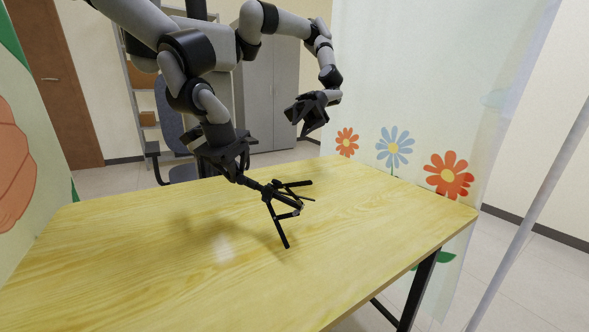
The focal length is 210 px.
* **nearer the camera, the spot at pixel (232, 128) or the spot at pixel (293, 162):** the spot at pixel (232, 128)
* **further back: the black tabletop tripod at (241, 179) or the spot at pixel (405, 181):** the spot at pixel (405, 181)
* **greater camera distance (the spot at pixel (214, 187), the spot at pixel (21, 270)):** the spot at pixel (214, 187)
